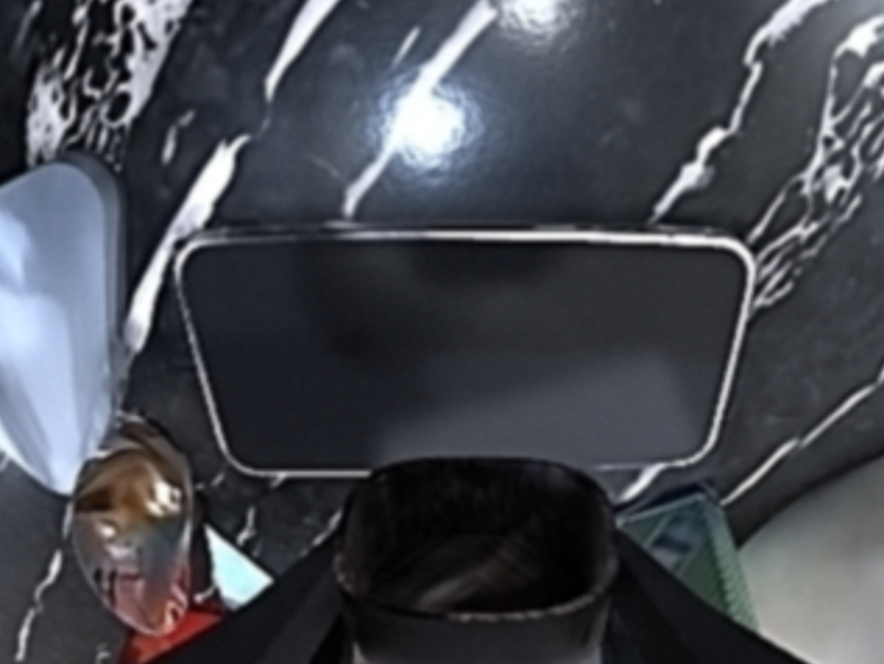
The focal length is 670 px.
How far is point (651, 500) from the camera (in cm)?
20.3
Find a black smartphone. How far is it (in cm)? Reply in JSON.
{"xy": [361, 366], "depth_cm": 16.8}
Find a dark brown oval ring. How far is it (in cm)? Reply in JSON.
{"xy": [508, 606], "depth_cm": 11.1}
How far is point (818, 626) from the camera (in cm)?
16.8
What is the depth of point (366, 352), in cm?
16.6
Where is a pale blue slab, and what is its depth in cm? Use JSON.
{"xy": [57, 258], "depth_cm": 14.1}
